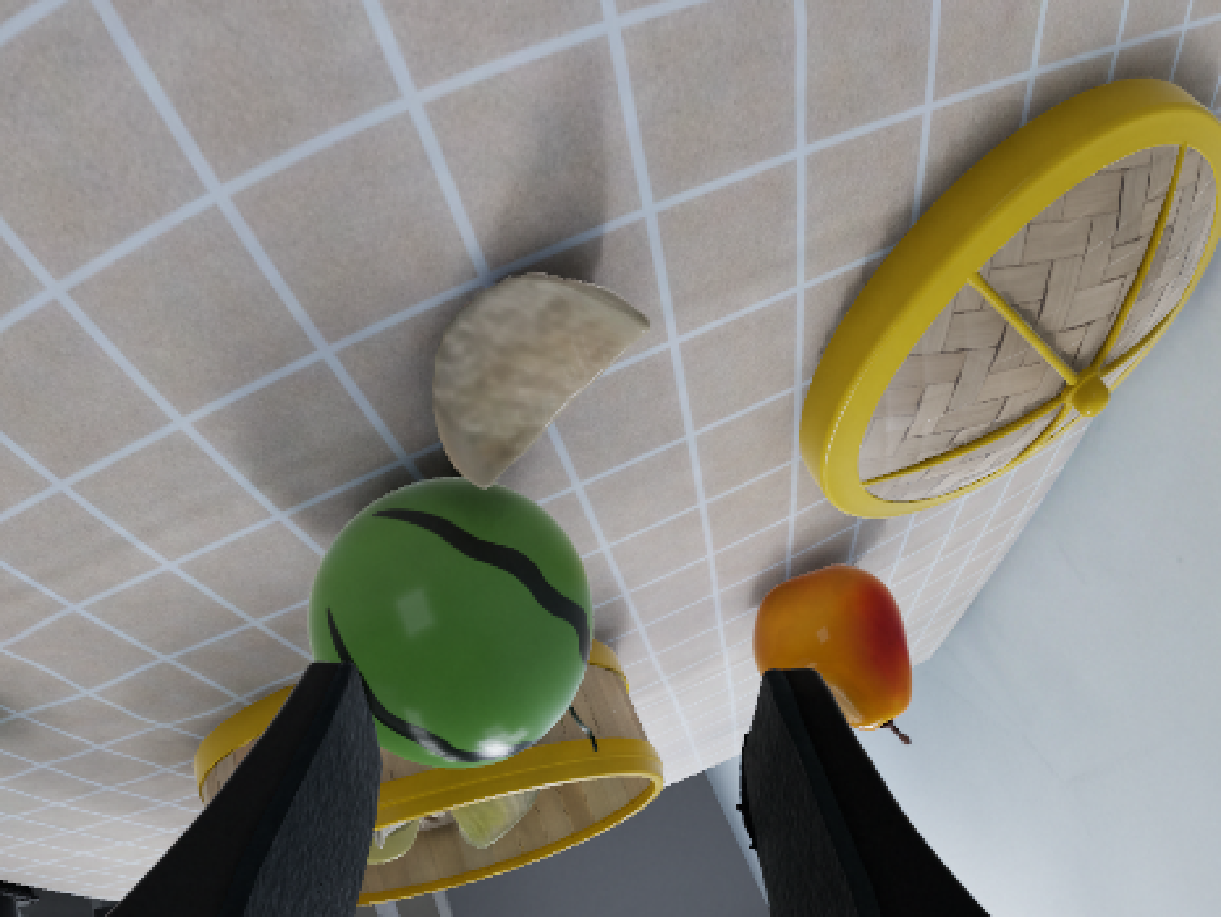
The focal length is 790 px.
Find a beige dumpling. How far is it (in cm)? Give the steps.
Pixel: (496, 362)
Opposite edges: (464, 303), (565, 407)
Apparent size = sqrt((565 - 464)^2 + (407 - 303)^2) = 145 px
Real size: about 3.1 cm
Distance = focal length * real size / apparent size = 790 * 3.1 / 145 = 16.9 cm
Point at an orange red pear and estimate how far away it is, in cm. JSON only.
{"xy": [860, 617], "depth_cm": 35.0}
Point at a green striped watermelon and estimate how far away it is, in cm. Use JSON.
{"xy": [438, 577], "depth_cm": 17.1}
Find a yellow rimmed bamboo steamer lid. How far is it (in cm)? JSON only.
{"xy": [1036, 229], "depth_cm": 19.9}
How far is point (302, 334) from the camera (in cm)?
16.1
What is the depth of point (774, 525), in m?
0.326
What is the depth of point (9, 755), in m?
0.253
